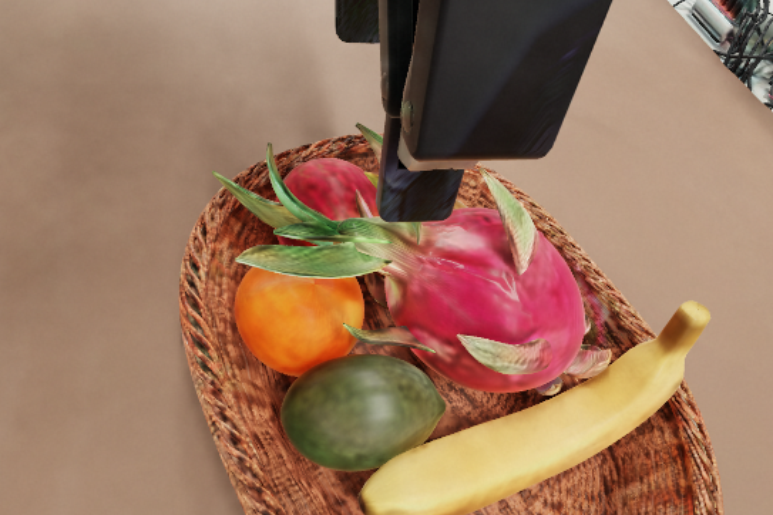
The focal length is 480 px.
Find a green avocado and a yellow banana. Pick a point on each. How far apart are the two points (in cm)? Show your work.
Green avocado: at (328, 413), depth ≈ 22.5 cm
Yellow banana: at (479, 461), depth ≈ 24.0 cm
Offset in the image plane ≈ 7.8 cm
Depth offset = 24.0 − 22.5 = 1.5 cm
Straight-line distance = √(offset in the image plane² + depth offset²) = √(7.8² + 1.5²) = 7.9 cm
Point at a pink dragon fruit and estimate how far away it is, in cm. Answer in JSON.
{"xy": [486, 329], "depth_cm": 24.0}
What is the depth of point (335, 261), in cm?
20.6
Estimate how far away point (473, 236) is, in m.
0.244
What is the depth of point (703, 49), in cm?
68.7
